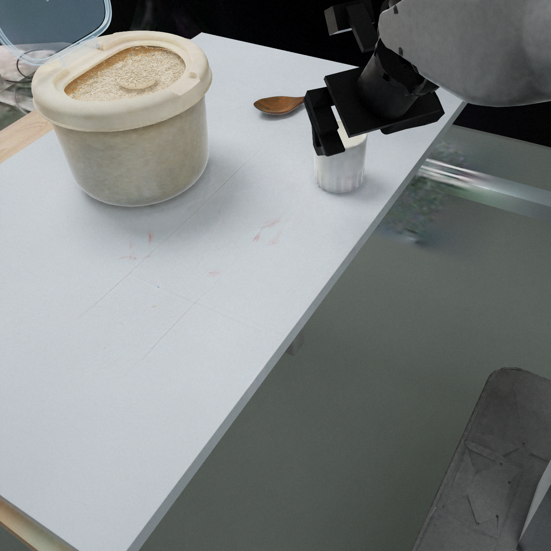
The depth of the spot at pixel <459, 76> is 411 millimetres.
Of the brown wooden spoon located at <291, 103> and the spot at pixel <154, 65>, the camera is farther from the brown wooden spoon located at <291, 103>.
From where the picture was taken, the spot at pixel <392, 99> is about 564 millimetres away.
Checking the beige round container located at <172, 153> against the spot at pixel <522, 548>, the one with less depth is the beige round container located at <172, 153>.
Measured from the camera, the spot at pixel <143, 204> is 745 millimetres away.
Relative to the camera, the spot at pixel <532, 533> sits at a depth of 817 millimetres.
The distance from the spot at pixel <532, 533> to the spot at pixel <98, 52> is 826 millimetres.
